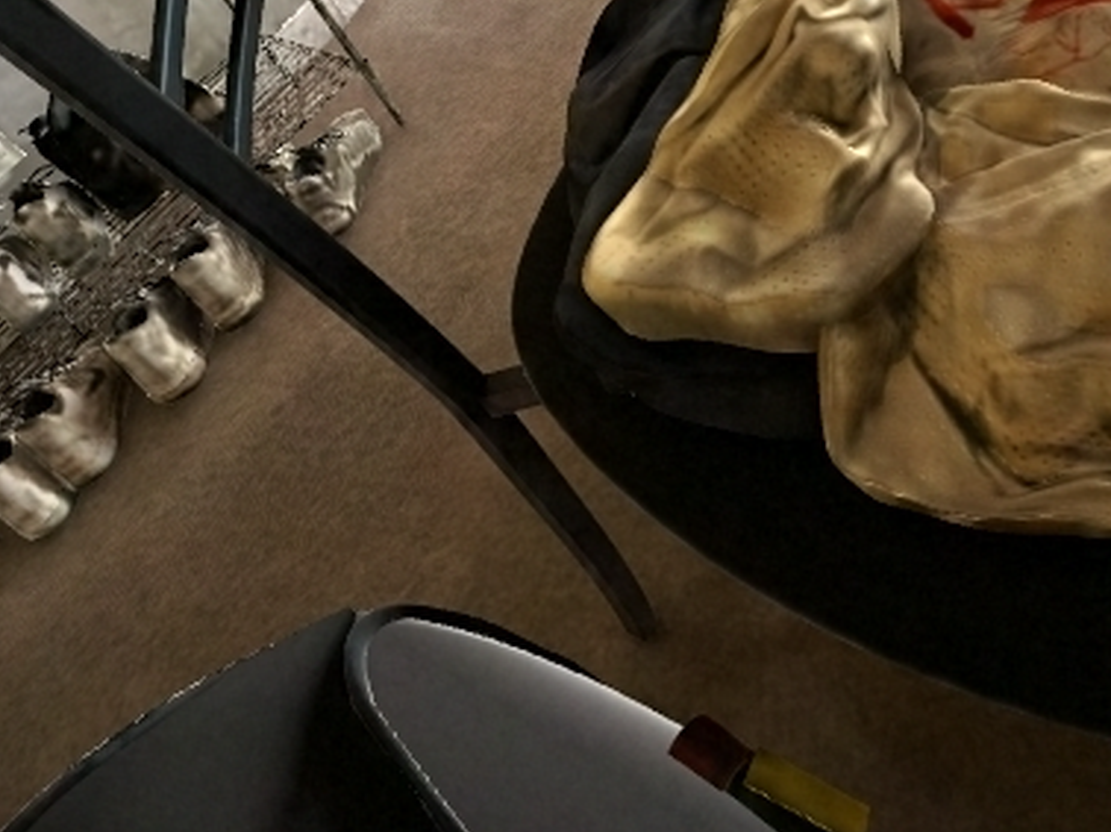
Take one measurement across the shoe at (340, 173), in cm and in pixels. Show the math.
Real span ≈ 13.1 cm
Endpoints: (316, 138), (361, 205)
Span in the image = √((361 - 316)² + (205 - 138)²) = 81 px
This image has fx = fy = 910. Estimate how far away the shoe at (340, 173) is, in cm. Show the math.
Depth = focal length × real span / span in the image = 910 × 13.1 / 81 = 147.2 cm
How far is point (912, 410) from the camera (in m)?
0.332
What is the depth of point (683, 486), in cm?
40.6
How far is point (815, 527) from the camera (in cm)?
37.0
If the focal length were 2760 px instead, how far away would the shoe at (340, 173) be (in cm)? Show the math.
Depth = focal length × real span / span in the image = 2760 × 13.1 / 81 = 446.4 cm
